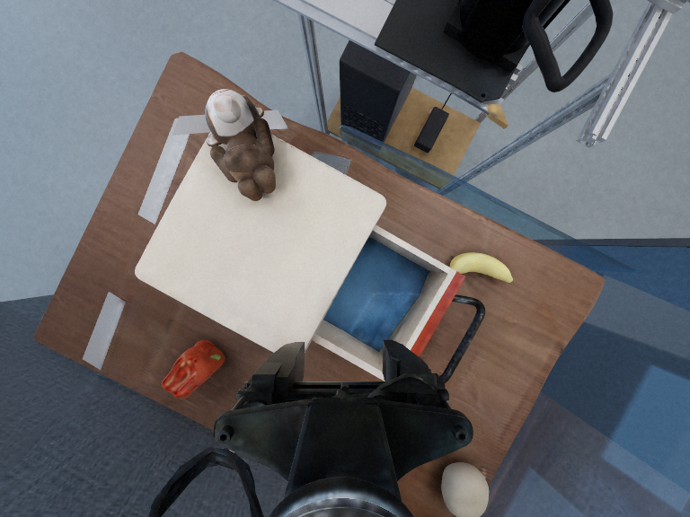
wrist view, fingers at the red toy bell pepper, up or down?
down
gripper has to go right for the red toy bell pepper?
no
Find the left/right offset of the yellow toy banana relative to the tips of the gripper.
0.169 m to the right
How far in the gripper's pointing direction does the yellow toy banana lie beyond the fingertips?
approximately 0.105 m
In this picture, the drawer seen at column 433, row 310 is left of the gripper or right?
right
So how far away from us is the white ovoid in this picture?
approximately 0.250 m
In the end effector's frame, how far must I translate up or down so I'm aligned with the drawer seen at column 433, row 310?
0.023 m up
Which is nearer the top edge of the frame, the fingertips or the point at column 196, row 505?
the fingertips
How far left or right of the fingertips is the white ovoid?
0.139 m to the right
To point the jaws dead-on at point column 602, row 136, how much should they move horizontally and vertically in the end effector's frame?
0.317 m to the right; 0.218 m up
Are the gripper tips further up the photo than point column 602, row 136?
no
